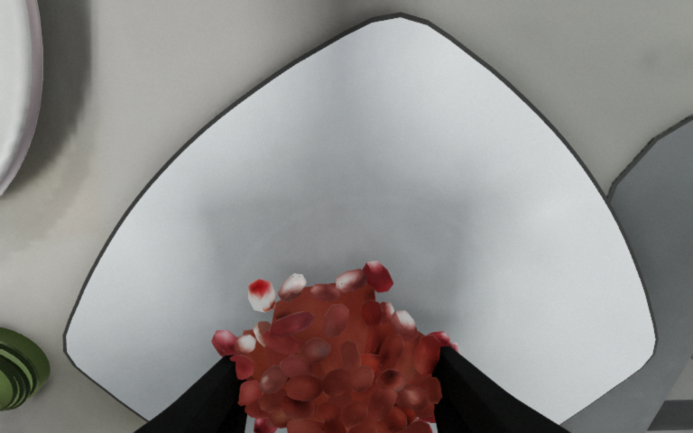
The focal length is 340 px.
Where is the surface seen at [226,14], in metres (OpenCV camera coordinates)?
(-0.036, -0.061, 0.103)

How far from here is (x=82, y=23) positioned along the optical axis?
0.103 m

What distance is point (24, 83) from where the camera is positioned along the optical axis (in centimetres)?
8.5

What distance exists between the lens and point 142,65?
108mm

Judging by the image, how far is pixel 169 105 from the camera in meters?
0.112

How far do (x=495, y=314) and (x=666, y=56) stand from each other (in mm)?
106

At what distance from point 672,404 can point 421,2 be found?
0.882 feet

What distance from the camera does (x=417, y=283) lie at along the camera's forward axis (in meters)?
0.136

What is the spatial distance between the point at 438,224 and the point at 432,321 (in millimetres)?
45

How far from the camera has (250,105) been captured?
0.314 feet

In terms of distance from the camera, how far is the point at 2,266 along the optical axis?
0.133 metres

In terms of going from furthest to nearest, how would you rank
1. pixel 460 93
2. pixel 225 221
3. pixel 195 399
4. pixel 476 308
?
pixel 476 308 → pixel 225 221 → pixel 460 93 → pixel 195 399

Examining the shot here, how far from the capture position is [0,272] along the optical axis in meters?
0.134

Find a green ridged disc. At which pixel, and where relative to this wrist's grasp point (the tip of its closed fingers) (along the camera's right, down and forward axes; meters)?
[20, 380], offset (-0.129, 0.023, 0.032)

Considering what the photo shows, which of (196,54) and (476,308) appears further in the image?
(476,308)

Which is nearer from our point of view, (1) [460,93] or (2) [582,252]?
(1) [460,93]

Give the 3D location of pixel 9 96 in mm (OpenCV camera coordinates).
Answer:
(-84, -30, 85)

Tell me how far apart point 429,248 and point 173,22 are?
11.2 cm
